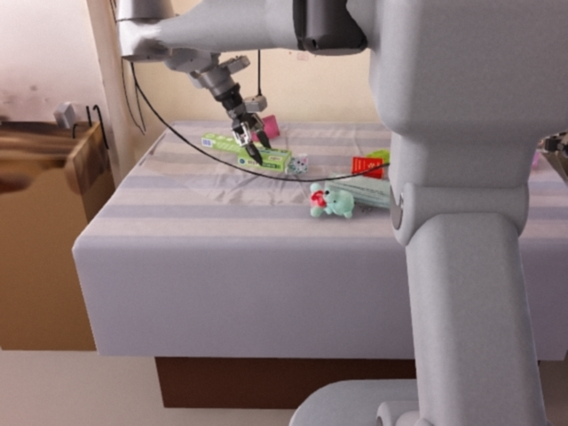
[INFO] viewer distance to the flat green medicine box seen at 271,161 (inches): 54.0
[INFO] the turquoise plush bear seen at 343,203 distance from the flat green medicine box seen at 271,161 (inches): 8.7
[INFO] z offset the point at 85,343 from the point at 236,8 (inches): 35.7
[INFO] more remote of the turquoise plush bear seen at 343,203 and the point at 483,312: turquoise plush bear seen at 343,203
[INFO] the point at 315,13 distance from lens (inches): 30.8
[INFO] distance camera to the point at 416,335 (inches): 34.5
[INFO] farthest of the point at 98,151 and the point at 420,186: point at 98,151
